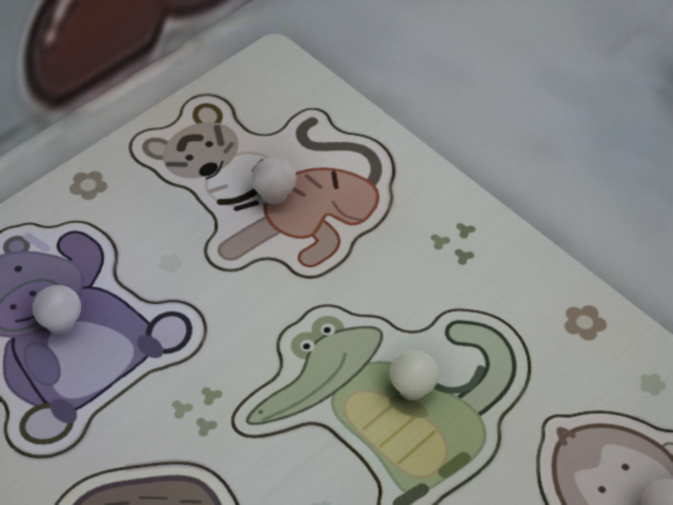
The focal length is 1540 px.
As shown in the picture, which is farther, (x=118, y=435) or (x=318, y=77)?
(x=318, y=77)

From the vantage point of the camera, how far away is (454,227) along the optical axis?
398 mm

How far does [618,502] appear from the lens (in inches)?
13.84

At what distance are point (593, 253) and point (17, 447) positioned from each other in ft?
0.51

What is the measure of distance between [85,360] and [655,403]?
137 millimetres

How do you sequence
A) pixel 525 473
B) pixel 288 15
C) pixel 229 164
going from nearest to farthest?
pixel 525 473
pixel 229 164
pixel 288 15

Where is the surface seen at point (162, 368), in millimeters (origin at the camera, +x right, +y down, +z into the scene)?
(-42, 28, 371)

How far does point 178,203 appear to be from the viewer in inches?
15.78

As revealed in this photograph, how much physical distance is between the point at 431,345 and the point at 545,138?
0.266 ft

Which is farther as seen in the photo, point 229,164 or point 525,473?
point 229,164

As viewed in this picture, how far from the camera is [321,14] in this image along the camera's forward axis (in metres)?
0.45

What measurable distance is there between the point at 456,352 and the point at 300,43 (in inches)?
4.60

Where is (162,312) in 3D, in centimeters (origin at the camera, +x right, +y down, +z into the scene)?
(-4.3, 1.5, 38.0)

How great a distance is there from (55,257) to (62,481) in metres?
0.06

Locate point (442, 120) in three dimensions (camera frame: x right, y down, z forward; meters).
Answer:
(0.029, -0.037, 0.428)

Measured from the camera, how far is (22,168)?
414mm

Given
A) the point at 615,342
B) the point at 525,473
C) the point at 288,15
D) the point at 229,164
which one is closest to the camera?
the point at 525,473

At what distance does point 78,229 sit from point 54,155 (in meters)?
0.03

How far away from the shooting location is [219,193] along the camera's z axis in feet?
1.32

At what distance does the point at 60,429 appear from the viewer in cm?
35.9

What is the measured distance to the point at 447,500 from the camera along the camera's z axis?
351 mm

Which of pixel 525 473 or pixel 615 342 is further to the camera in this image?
pixel 615 342

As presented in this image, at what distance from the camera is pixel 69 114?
426mm
